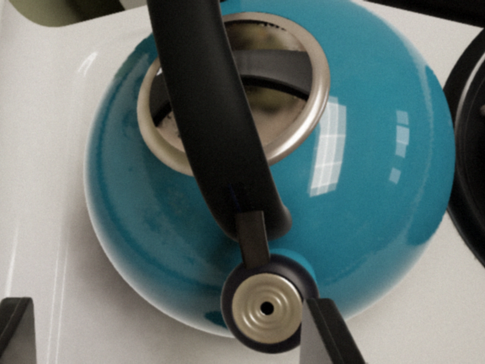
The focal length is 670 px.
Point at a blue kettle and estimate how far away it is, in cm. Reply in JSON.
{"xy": [315, 238], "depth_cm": 29.2}
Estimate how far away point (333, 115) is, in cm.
29.7
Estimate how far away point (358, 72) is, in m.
0.306
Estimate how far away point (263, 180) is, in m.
0.249
